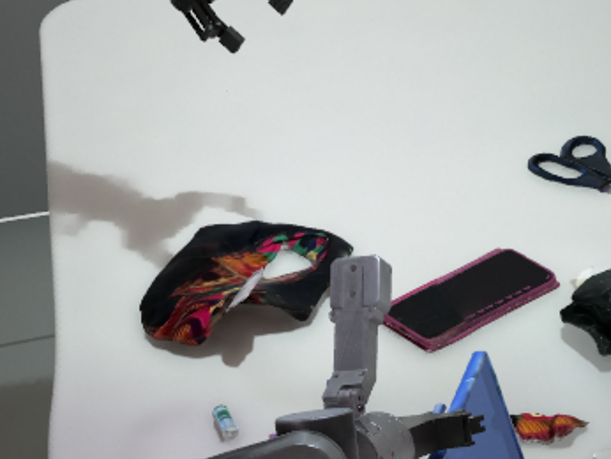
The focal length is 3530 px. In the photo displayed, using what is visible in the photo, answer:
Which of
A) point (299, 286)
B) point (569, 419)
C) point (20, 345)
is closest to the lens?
point (569, 419)

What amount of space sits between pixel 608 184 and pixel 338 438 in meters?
0.85

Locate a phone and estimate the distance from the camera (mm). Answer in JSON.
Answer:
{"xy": [511, 288], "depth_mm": 3187}

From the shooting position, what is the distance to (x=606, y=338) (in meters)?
3.08

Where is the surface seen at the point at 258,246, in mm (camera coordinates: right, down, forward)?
(-44, 16, 3304)

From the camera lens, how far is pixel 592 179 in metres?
3.33

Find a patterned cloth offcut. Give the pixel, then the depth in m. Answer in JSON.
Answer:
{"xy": [528, 428], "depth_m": 3.019}

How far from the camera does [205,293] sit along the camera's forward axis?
3213mm

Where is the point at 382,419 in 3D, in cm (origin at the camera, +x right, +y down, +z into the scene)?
(5.8, 14.2, 264.7)

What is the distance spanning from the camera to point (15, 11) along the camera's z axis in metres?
4.69

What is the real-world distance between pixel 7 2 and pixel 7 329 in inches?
17.10

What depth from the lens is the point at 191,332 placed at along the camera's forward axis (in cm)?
317.4

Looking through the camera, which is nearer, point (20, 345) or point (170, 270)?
point (170, 270)

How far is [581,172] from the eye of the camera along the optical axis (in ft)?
10.97

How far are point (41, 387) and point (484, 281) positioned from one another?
141.8cm

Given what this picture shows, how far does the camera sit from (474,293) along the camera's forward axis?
10.456 ft

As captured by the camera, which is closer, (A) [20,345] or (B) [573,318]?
(B) [573,318]

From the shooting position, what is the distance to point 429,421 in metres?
2.72

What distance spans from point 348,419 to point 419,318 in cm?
62.3

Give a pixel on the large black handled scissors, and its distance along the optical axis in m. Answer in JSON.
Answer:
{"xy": [590, 168], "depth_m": 3.348}
